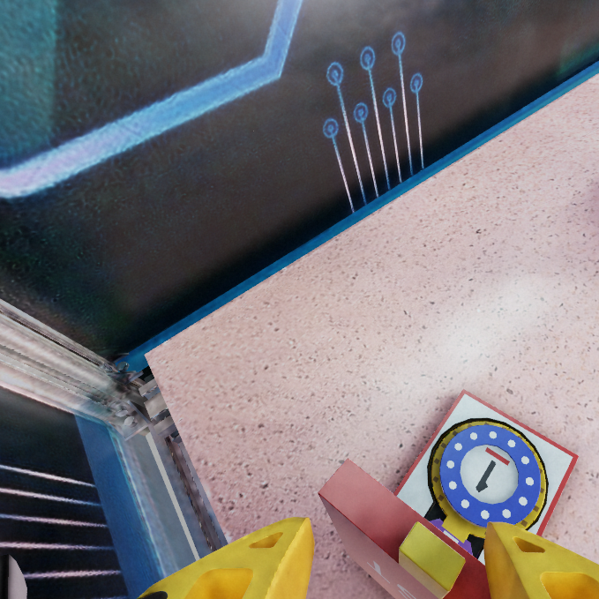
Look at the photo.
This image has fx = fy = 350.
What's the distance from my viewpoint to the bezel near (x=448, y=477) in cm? 18.8 cm.
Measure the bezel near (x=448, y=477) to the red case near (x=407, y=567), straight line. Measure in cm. 12.1 cm.
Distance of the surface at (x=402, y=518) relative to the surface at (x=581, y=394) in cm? 20.0 cm.
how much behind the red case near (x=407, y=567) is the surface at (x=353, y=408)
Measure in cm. 17.8 cm.
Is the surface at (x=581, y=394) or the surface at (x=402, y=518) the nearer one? The surface at (x=402, y=518).
